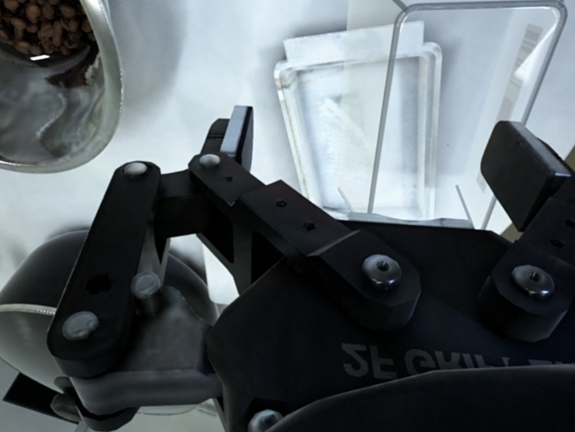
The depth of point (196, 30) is 0.266 metres.
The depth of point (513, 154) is 0.137 metres.
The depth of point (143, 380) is 0.072 metres.
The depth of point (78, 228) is 0.452 metres.
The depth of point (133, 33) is 0.274 metres.
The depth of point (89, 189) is 0.400 metres.
